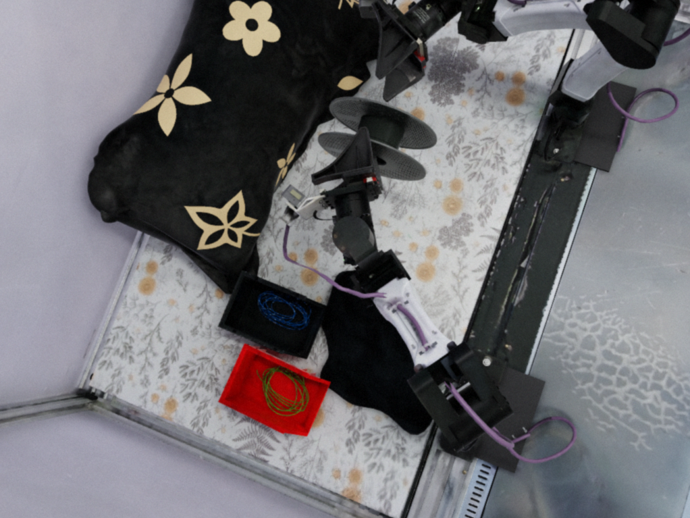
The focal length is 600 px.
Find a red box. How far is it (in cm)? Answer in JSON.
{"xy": [242, 396], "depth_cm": 122.0}
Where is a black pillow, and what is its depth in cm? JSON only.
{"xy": [281, 26], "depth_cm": 111.4}
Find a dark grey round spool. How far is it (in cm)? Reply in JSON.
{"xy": [387, 141], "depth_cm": 103.4}
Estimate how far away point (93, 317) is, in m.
1.272
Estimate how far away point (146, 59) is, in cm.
115.1
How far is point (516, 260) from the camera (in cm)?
119.9
